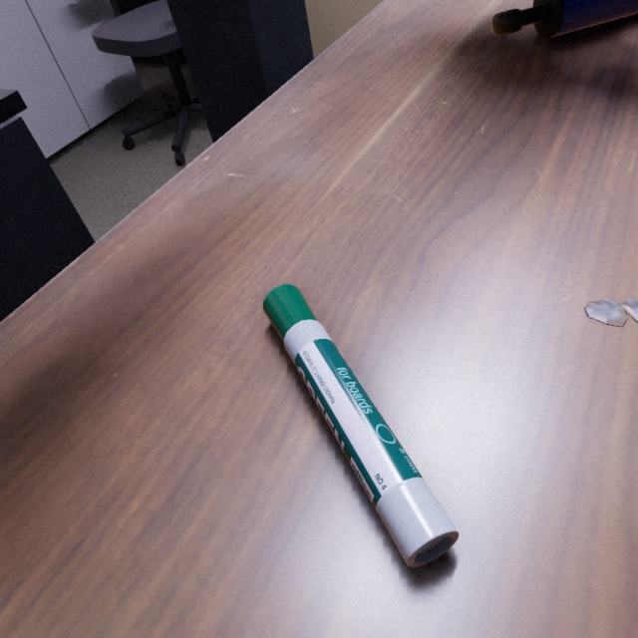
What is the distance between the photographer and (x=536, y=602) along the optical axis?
0.141 meters

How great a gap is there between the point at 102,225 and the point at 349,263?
6.370 ft

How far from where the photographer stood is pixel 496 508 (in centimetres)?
15.9

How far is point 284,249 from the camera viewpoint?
26.5 cm

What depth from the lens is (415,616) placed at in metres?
0.143

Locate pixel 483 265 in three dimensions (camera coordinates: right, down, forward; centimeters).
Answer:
(7.5, -2.4, 23.4)

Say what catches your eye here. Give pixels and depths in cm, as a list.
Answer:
- green marker cap (288, 304): 21.1 cm

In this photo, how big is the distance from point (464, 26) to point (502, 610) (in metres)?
0.448

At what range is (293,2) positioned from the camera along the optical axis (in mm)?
760

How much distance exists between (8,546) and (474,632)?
15.2 centimetres

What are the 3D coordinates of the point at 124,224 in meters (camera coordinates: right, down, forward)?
(-0.115, -0.056, 0.306)

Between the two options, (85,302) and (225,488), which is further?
(85,302)

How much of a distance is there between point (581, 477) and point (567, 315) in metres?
0.070

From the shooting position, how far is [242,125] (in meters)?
0.374

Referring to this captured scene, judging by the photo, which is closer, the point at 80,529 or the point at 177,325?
the point at 80,529

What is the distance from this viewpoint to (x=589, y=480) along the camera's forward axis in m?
0.161

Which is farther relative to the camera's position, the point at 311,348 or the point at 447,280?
the point at 447,280

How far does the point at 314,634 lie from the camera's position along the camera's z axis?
0.144 meters
